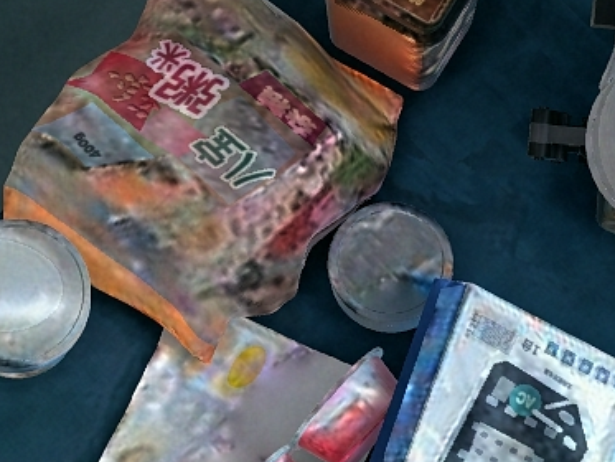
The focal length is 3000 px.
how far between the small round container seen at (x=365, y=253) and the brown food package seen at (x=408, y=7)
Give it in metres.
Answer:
About 0.14 m.
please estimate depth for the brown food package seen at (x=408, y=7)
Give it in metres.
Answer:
About 1.53 m.
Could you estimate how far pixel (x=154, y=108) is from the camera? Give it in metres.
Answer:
About 1.58 m.
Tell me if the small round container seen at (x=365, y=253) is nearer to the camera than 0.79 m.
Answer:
No.
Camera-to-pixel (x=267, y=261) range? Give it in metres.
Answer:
About 1.58 m.
